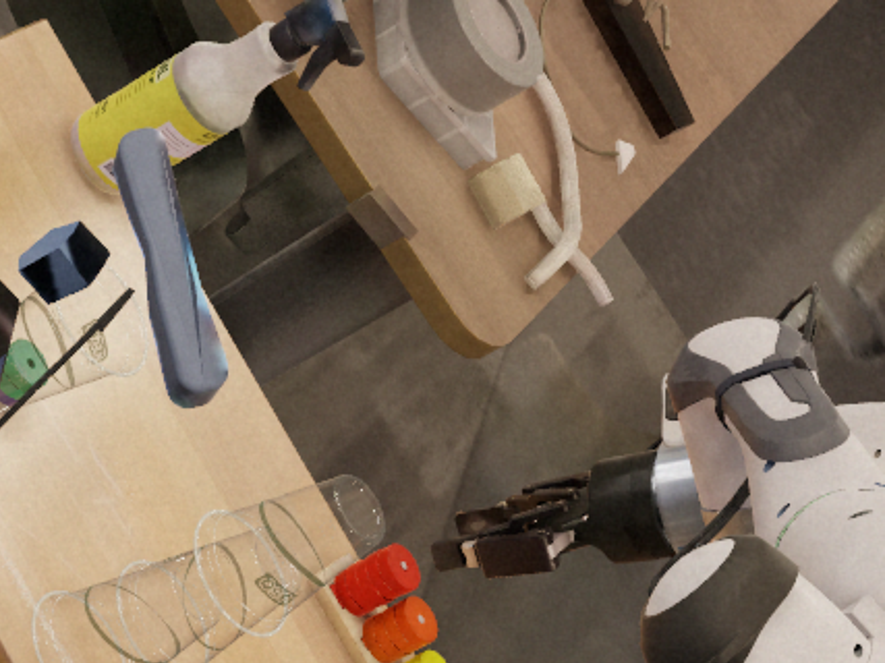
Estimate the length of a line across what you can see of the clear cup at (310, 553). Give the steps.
Real size ≈ 12.5 cm
Opposite edges: (203, 583), (382, 534)
Size in the image = √((382 - 203)² + (583 - 534)²) = 186 px
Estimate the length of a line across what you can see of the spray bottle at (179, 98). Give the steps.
Real size ≈ 6.7 cm
Opposite edges: (159, 65), (207, 144)
Size in the image = √((207 - 159)² + (144 - 65)²) = 92 px
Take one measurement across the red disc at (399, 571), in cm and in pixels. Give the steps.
Real size ≈ 3.7 cm
Opposite edges: (387, 547), (410, 592)
Size in the image = √((410 - 387)² + (592 - 547)²) = 51 px
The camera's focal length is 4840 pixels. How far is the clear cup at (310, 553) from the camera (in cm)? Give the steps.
Distance from the camera = focal length × real size / size in the image = 4840 × 12.5 / 186 = 325.3 cm
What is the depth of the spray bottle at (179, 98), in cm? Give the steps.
Distance from the camera = focal length × real size / size in the image = 4840 × 6.7 / 92 = 352.5 cm
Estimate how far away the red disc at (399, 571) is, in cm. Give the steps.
Distance from the camera = focal length × real size / size in the image = 4840 × 3.7 / 51 = 351.1 cm
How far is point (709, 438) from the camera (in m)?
3.208
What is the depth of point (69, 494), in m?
3.360
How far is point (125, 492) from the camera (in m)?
3.413
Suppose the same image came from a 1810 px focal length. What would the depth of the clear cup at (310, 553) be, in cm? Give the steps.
Distance from the camera = focal length × real size / size in the image = 1810 × 12.5 / 186 = 121.6 cm
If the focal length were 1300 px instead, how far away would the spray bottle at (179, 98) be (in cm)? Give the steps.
Distance from the camera = focal length × real size / size in the image = 1300 × 6.7 / 92 = 94.7 cm
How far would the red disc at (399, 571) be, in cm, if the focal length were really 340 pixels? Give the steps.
Distance from the camera = focal length × real size / size in the image = 340 × 3.7 / 51 = 24.7 cm
